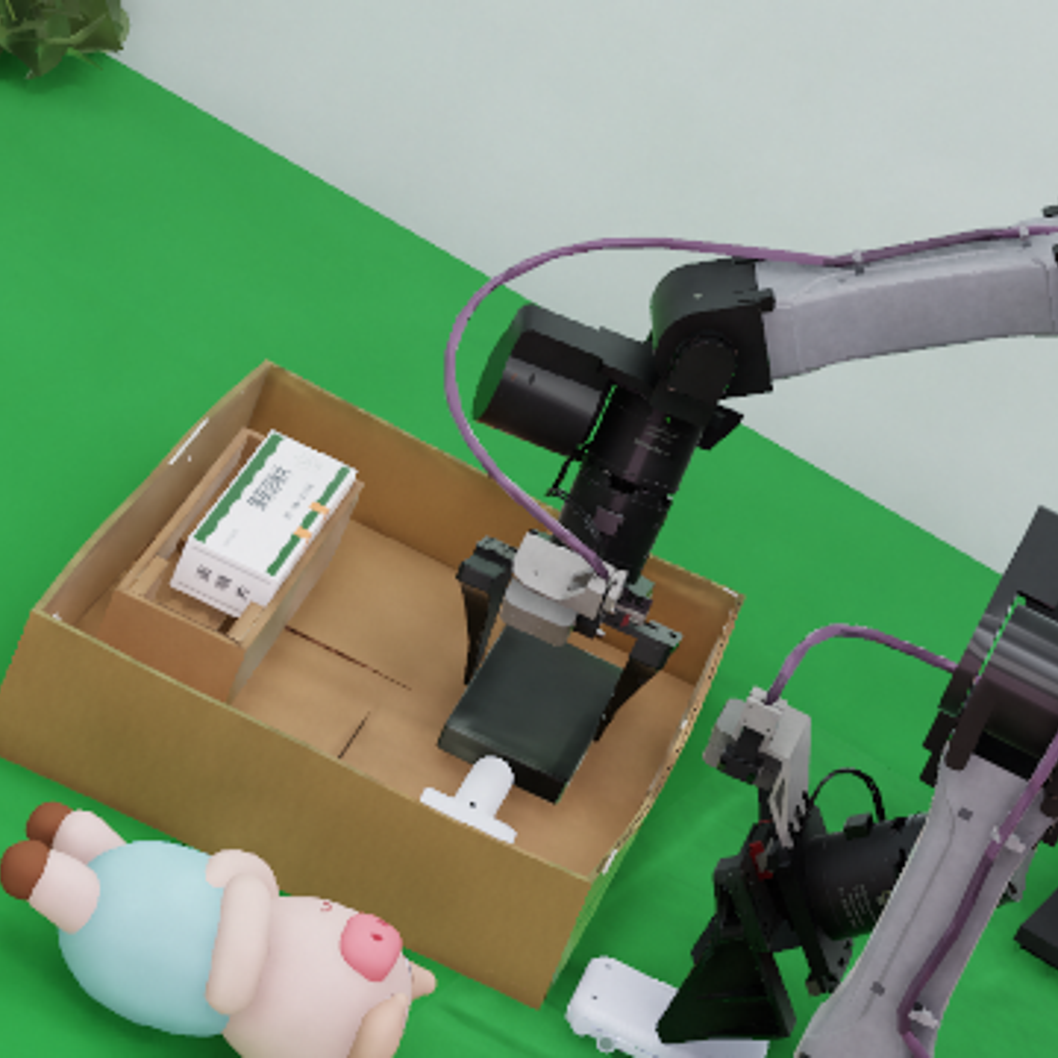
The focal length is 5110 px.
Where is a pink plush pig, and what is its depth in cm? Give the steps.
Pixel: (180, 927)
Edges: (0, 875), (408, 1007)
Size in the image = √((408 - 0)² + (1007 - 875)²) = 429 px
Real size ≈ 21.5 cm
Depth = focal length × real size / size in the image = 5110 × 21.5 / 429 = 256.1 cm
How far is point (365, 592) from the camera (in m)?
3.079
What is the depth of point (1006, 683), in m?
2.405
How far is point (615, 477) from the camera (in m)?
2.928
